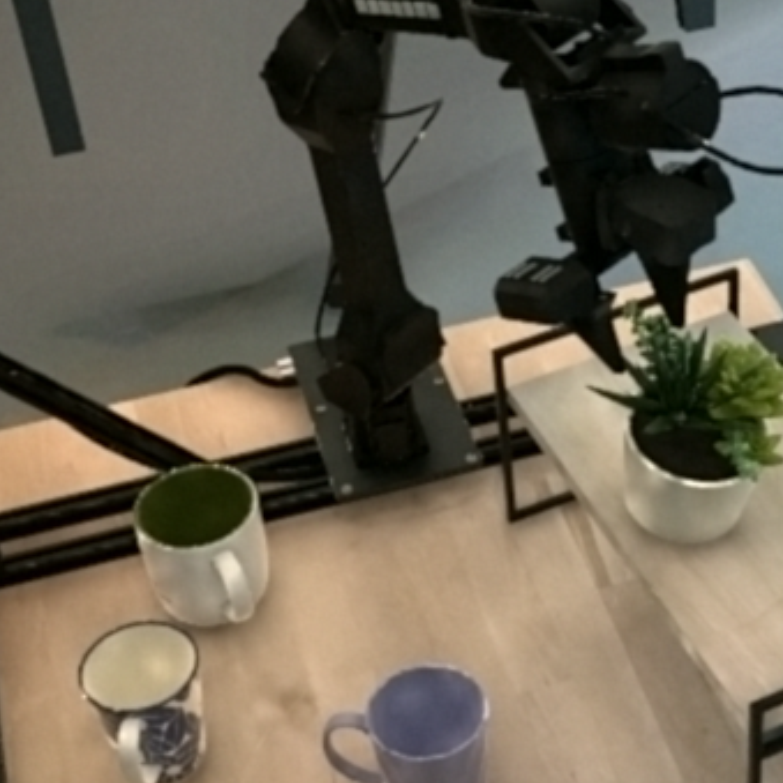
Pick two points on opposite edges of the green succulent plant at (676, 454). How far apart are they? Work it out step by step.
Physical size ≈ 14.2 cm
Edge pixels: (650, 531), (715, 342)
Apparent size = √((715 - 650)² + (531 - 342)²) = 200 px
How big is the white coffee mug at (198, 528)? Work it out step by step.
Physical size ≈ 12.7 cm
Edge pixels: (186, 467), (218, 623)
Apparent size = √((218 - 186)² + (623 - 467)²) = 159 px
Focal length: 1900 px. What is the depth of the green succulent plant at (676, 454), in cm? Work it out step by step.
Distance from the camera = focal length × physical size / apparent size = 1900 × 14.2 / 200 = 134.9 cm
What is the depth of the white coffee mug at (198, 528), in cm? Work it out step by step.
Distance from the camera = focal length × physical size / apparent size = 1900 × 12.7 / 159 = 151.8 cm
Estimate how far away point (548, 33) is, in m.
1.172
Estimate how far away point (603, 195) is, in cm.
121.9
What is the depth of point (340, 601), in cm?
153.3
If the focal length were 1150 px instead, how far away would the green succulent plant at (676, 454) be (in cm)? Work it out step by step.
Distance from the camera = focal length × physical size / apparent size = 1150 × 14.2 / 200 = 81.7 cm
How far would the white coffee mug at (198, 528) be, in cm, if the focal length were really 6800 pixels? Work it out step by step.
Distance from the camera = focal length × physical size / apparent size = 6800 × 12.7 / 159 = 543.1 cm
